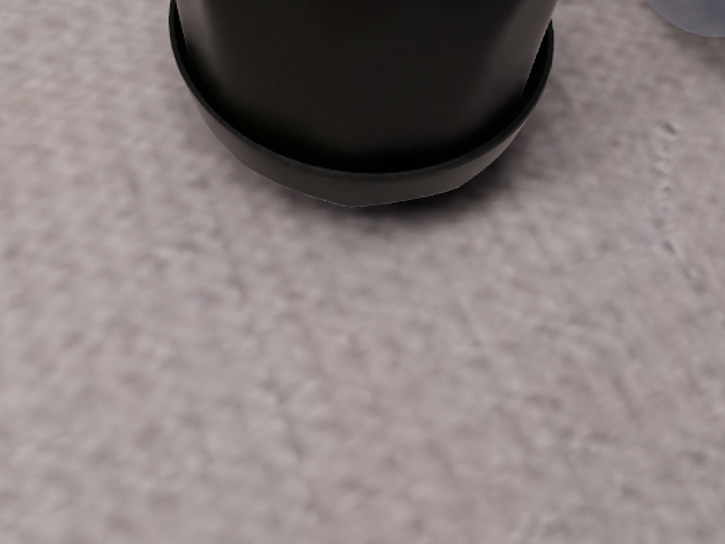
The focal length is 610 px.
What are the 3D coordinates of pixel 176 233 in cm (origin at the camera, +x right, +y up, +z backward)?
(-3.9, 0.8, -12.9)

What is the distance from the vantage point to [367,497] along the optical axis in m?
0.111

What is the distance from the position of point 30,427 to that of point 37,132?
6.4 cm

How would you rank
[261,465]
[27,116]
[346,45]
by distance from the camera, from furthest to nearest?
[27,116] > [261,465] > [346,45]

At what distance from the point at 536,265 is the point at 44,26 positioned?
0.127 m

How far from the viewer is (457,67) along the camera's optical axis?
0.321 ft

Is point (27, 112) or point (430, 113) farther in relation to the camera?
point (27, 112)

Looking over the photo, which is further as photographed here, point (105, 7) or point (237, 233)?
point (105, 7)

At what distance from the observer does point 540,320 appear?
12.6 centimetres

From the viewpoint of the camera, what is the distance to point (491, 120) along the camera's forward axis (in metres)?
0.121

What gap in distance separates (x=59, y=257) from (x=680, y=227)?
13.4 cm

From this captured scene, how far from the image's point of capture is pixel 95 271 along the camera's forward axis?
4.93 inches

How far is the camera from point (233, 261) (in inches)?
5.02

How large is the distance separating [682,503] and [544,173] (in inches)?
2.91

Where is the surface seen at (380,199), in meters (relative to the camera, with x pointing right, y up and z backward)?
(0.004, 0.015, -0.124)

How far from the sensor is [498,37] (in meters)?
0.096

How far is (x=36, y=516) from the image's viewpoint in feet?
0.351

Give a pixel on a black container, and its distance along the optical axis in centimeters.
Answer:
(454, 174), 12.2 centimeters
